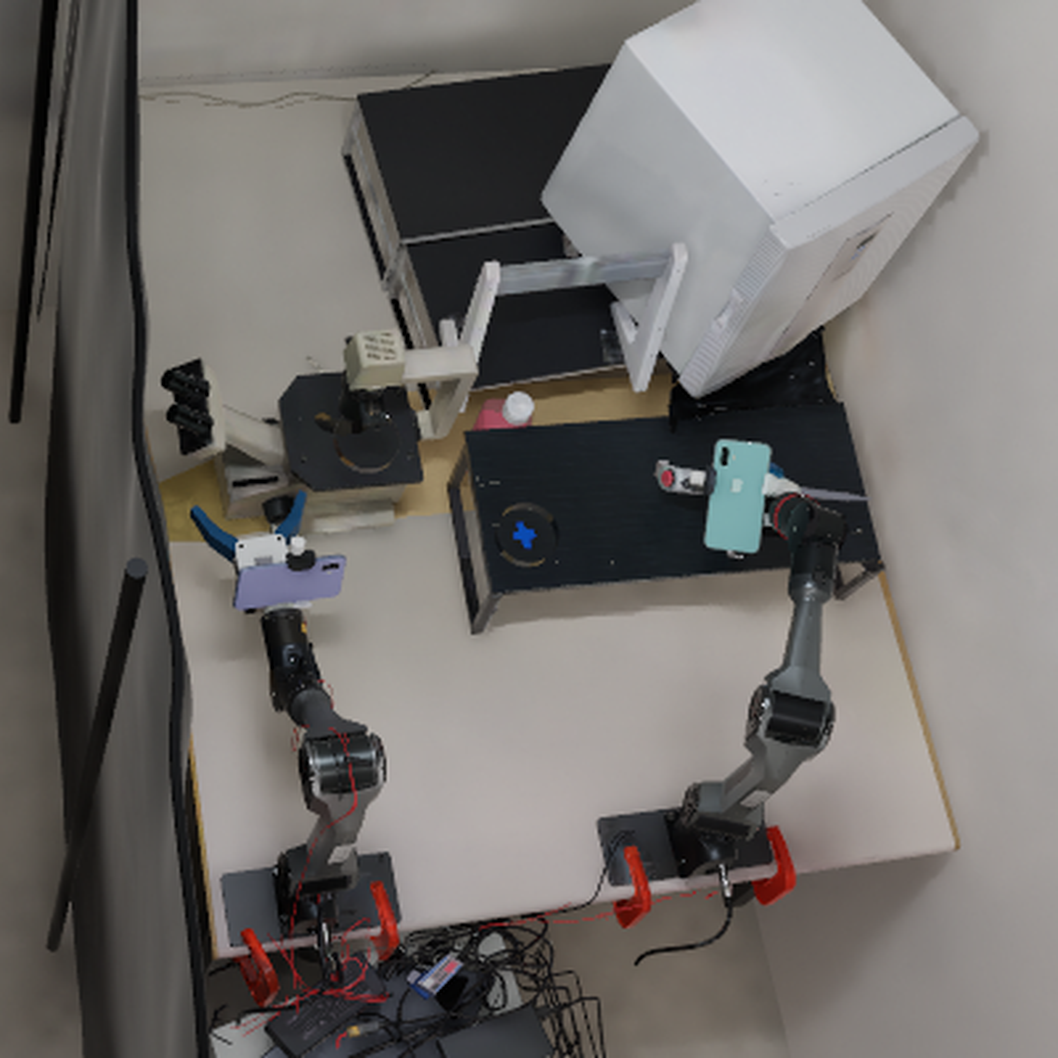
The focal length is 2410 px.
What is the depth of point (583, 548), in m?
3.394
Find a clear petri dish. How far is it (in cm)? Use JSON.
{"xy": [538, 540], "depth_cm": 338.4}
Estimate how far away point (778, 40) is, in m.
3.216
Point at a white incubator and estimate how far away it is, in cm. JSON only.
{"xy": [781, 244], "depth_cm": 308.0}
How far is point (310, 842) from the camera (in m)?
3.078
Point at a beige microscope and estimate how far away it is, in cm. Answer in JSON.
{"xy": [242, 445], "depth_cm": 331.7}
